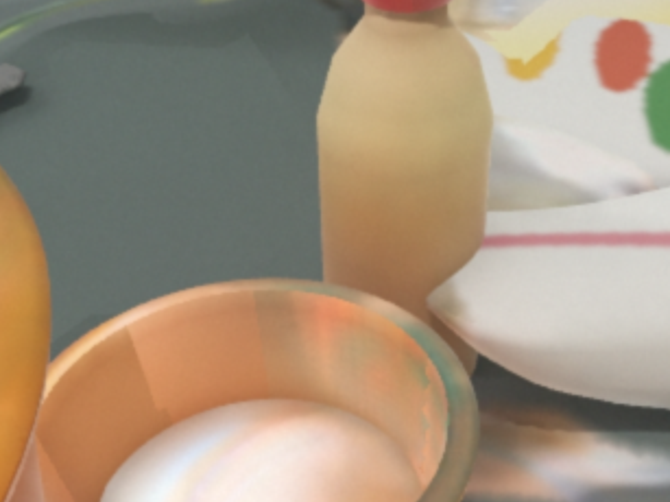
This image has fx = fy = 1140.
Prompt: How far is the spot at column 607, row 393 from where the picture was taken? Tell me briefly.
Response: About 0.360m.

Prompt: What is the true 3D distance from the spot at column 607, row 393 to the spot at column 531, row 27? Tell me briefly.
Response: Close to 0.179m.

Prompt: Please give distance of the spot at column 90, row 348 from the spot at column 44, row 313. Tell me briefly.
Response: The distance is about 0.181m.

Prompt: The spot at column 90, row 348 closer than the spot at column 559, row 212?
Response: Yes

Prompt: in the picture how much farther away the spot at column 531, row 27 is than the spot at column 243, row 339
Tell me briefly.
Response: It's 0.122m farther away.

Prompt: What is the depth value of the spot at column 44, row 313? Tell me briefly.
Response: It's 0.150m away.

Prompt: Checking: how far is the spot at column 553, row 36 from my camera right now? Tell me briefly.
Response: Somewhere near 0.468m.

